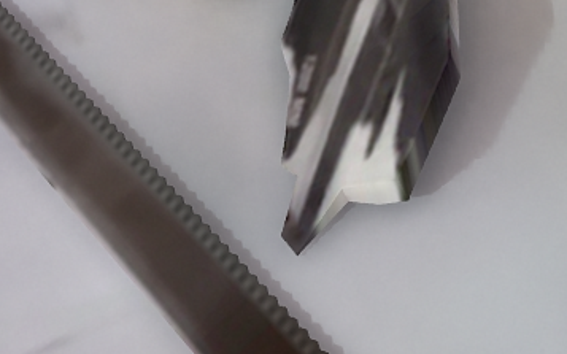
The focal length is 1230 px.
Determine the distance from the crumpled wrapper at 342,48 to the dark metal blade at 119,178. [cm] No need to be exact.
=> 7
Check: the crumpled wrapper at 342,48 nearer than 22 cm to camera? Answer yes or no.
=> no
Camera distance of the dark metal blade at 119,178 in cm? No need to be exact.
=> 35
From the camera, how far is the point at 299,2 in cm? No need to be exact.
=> 34
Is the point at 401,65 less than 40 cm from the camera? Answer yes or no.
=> yes
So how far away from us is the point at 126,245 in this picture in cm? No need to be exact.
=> 34
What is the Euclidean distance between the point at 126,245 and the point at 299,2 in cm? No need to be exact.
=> 8
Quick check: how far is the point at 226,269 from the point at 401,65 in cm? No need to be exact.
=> 7
